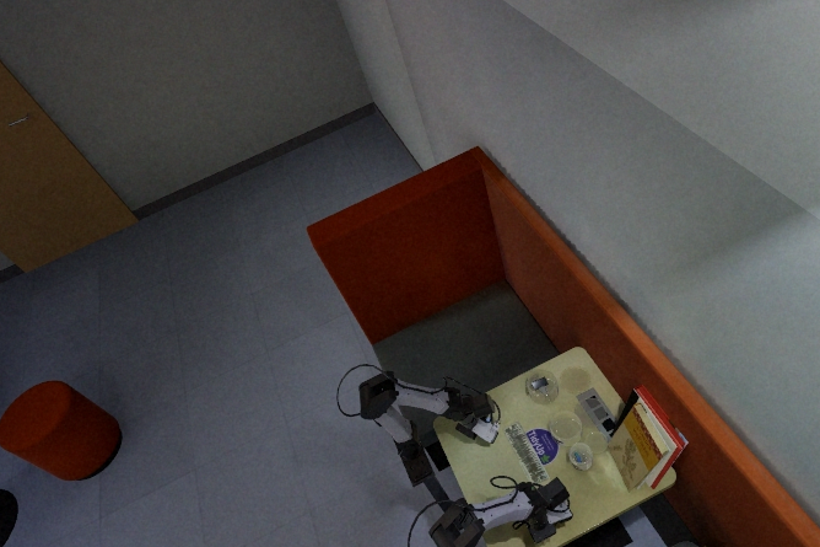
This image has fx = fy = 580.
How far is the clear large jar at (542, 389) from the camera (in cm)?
194.9
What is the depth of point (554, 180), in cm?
177.4
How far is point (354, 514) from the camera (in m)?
2.633
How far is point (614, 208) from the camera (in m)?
1.475
